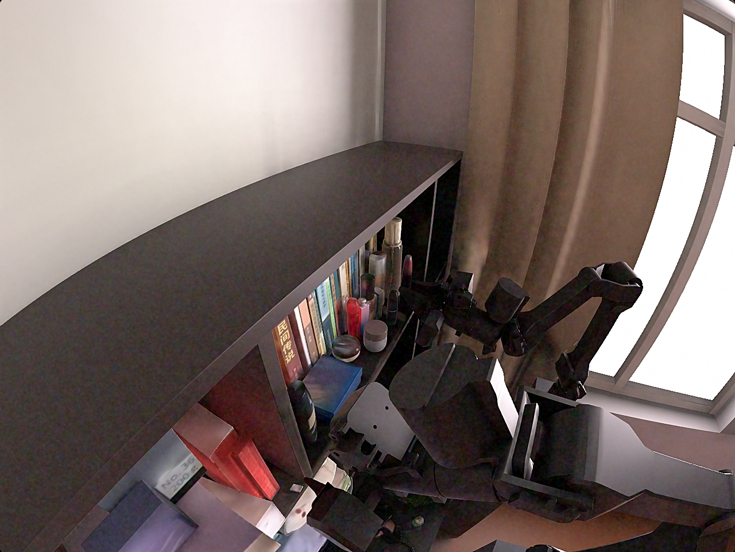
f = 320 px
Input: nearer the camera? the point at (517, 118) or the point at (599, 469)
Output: The point at (599, 469)
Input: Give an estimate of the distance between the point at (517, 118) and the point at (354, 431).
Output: Roughly 75.9 centimeters
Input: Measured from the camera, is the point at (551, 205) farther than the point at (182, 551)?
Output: Yes
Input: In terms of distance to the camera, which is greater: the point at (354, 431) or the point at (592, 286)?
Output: The point at (592, 286)
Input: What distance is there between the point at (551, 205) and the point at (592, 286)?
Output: Roughly 30.0 centimeters
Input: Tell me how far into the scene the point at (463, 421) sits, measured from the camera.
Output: Roughly 15.3 centimeters
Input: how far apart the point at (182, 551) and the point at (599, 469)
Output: Roughly 29.1 centimeters
